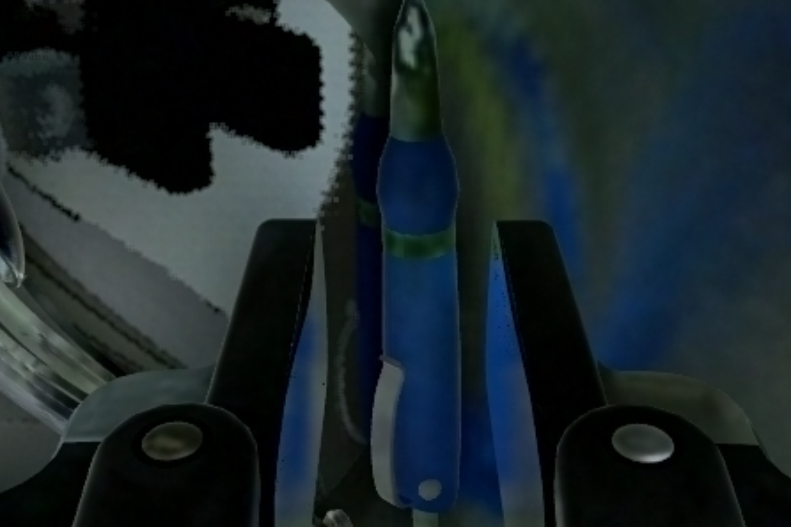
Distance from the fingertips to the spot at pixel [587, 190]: 4 cm.
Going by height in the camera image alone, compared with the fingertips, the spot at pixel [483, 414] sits lower.
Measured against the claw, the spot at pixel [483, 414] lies right.
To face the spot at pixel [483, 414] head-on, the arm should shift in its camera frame down.
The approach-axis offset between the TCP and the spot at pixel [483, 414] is 4 cm.
